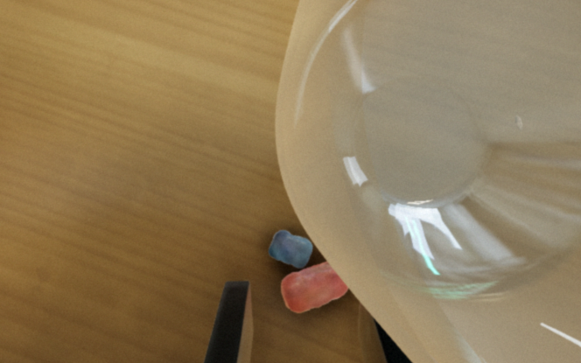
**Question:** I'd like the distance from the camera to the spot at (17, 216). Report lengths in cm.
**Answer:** 13.3 cm or so.

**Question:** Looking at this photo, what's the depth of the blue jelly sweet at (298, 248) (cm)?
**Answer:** That's 11.8 cm.

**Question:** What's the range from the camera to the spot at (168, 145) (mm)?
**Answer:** Around 127 mm.

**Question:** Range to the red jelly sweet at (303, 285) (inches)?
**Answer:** Estimated at 4.3 in.

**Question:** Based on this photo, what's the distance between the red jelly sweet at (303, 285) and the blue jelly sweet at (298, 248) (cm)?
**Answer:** Close to 1.4 cm.

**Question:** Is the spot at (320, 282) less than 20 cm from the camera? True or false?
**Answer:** true

